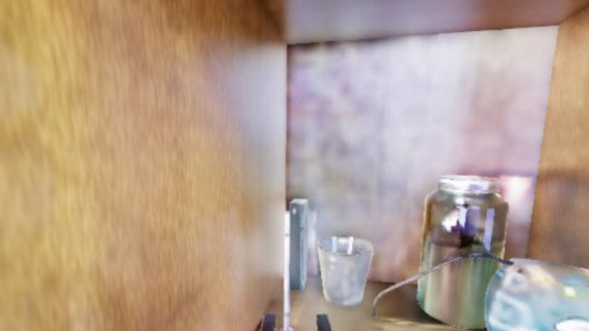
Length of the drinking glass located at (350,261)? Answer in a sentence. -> It's 94 mm long.
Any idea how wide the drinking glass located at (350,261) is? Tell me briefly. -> 60 mm wide.
